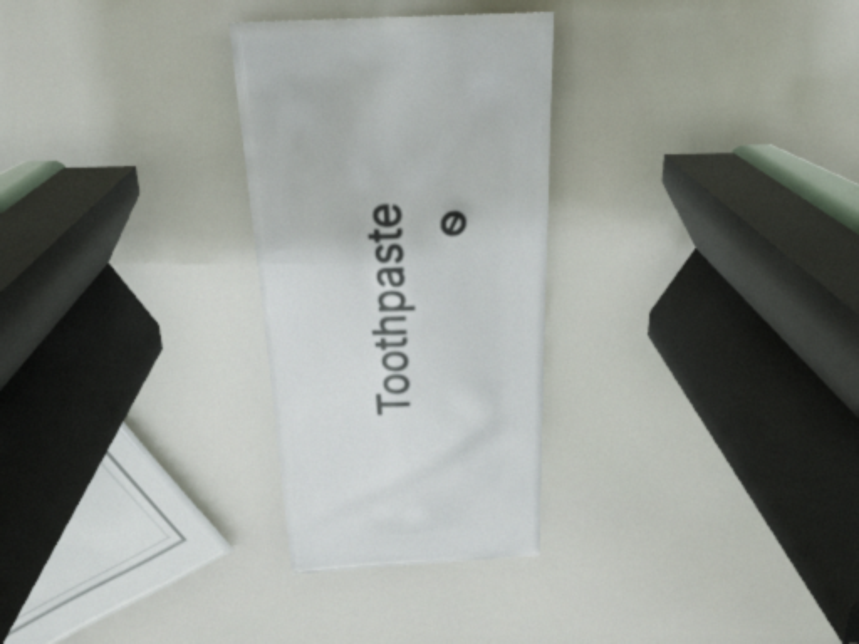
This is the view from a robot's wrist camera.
With respect to the gripper tips, the lateral displacement of the surface at x=140, y=572 is 4 centimetres to the left.
Relative to the gripper's fingertips, the surface at x=148, y=406 is positioned 4 centimetres to the left, 3 centimetres down and 2 centimetres forward.
In end-effector coordinates, the vertical delta from the gripper's pointing axis to the surface at x=140, y=572 is 6 centimetres down.
